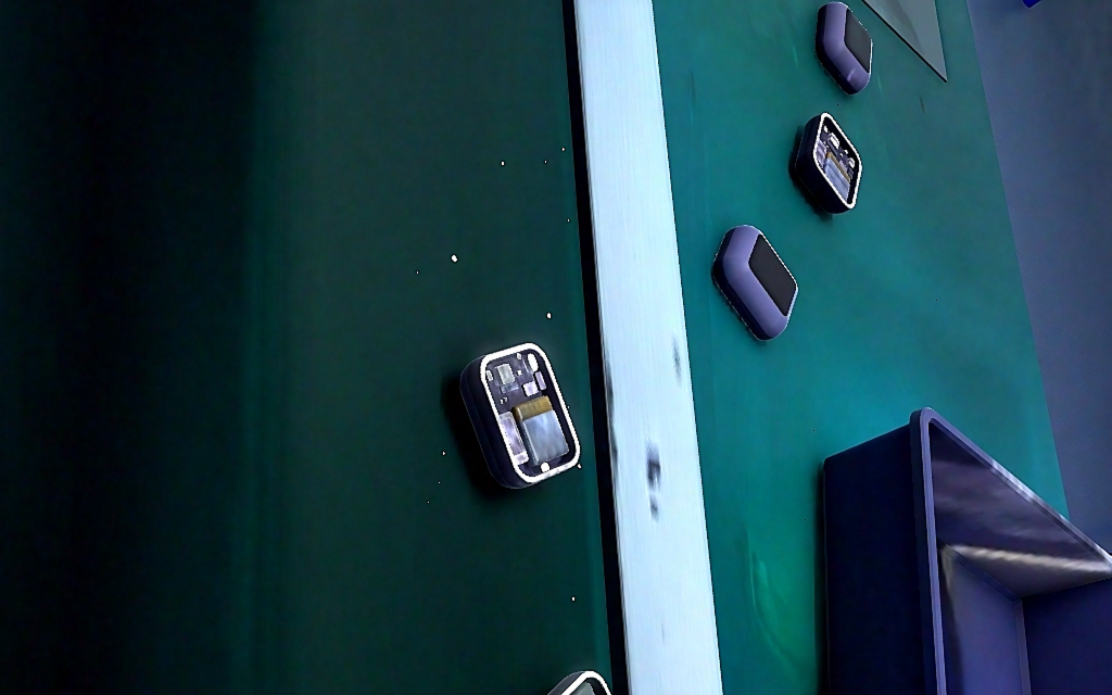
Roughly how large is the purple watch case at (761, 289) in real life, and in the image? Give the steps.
Physical span ≈ 4.7 cm
Edge pixels: (723, 236), (787, 325)
Apparent span = √((787 - 723)² + (325 - 236)²) = 110 px
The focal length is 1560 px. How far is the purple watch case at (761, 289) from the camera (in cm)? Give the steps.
Distance = focal length × physical span / apparent span = 1560 × 4.7 / 110 = 66.7 cm
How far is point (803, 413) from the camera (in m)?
0.69
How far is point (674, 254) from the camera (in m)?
0.63
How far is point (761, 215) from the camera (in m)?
0.72
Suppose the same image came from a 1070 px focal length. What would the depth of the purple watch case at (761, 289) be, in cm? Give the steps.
Distance = focal length × physical span / apparent span = 1070 × 4.7 / 110 = 45.7 cm
